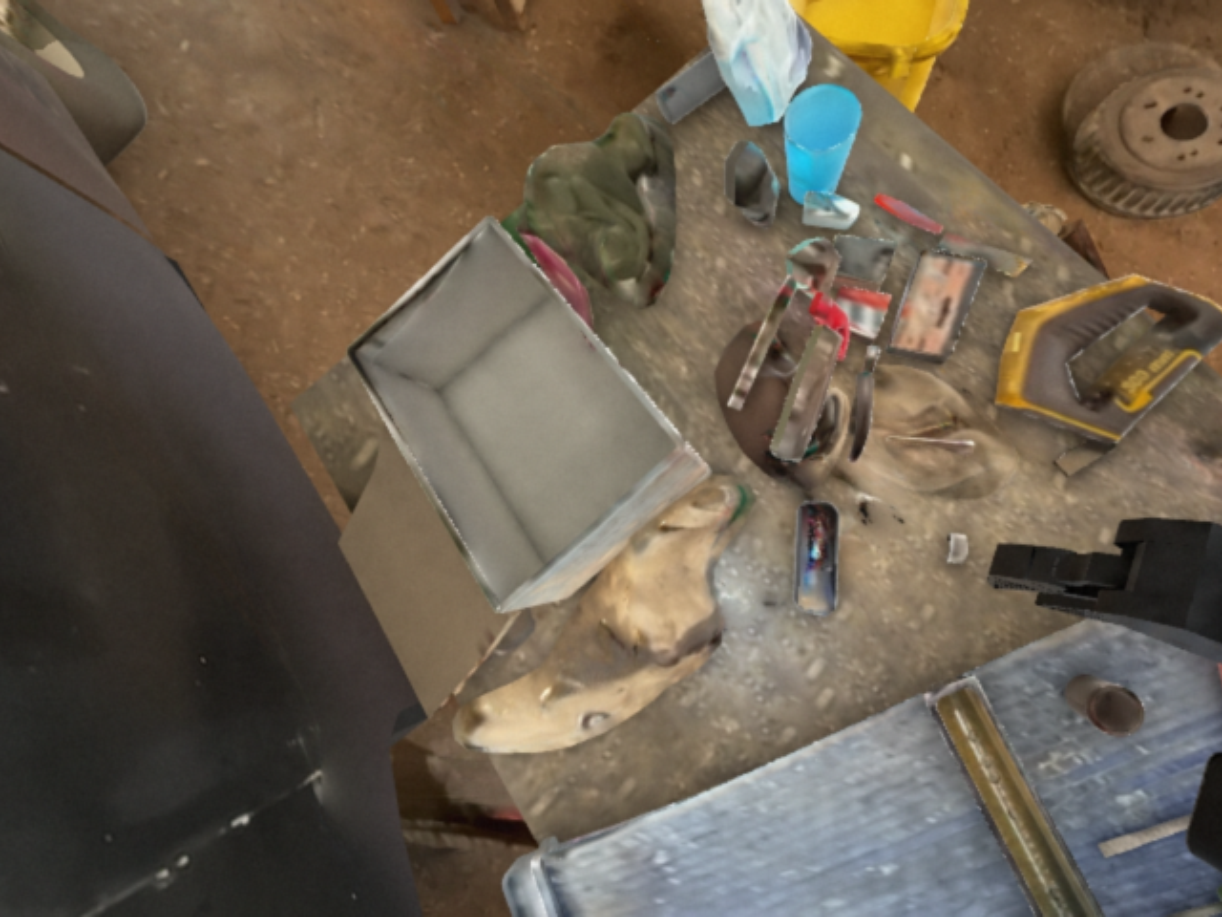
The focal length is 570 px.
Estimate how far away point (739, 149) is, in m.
0.581
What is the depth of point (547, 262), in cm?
55.5
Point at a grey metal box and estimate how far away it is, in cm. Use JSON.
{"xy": [585, 463], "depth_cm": 62.3}
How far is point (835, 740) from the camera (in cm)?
47.9
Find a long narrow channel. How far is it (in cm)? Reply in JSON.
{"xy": [967, 703], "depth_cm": 45.7}
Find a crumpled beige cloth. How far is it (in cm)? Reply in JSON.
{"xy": [673, 629], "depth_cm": 55.0}
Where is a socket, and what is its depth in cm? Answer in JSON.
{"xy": [1106, 703], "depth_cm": 43.6}
